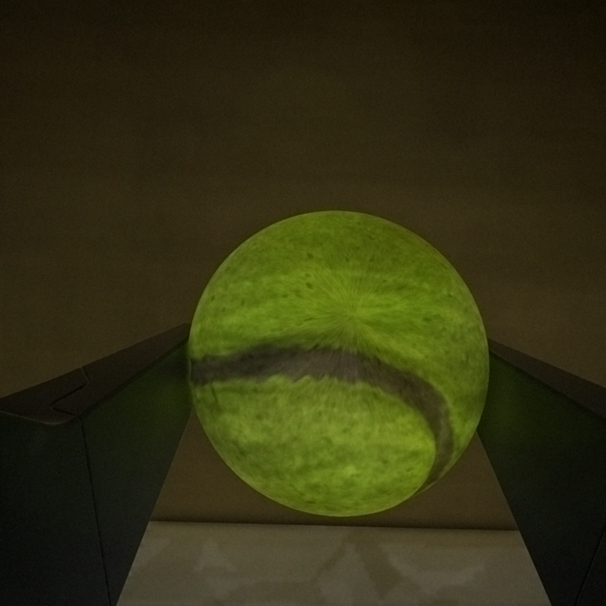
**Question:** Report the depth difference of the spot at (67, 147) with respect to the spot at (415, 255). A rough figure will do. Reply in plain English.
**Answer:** 0.14 m.

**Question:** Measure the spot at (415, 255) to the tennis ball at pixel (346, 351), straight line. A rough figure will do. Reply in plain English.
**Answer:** 0.02 m

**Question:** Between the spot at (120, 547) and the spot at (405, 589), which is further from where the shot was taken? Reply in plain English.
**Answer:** It would be the spot at (405, 589).

